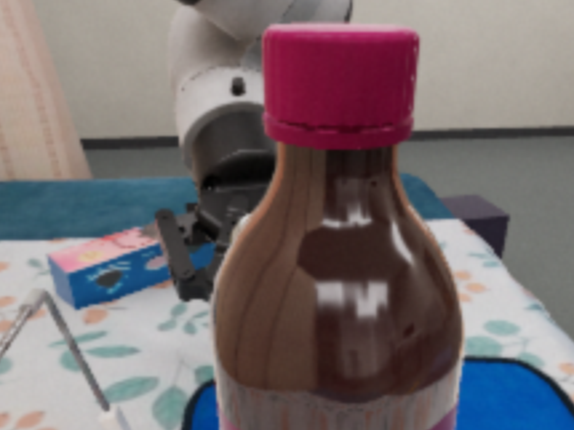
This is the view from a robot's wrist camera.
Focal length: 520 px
distance from the drink bottle at (319, 385) to the spot at pixel (337, 142) (centimeters): 4.7
nearer item, the spot at pixel (57, 276) vs the drink bottle at (319, 385): drink bottle at (319, 385)
range the spot at pixel (52, 260) to the spot at pixel (57, 276) (centimeters): 1.6
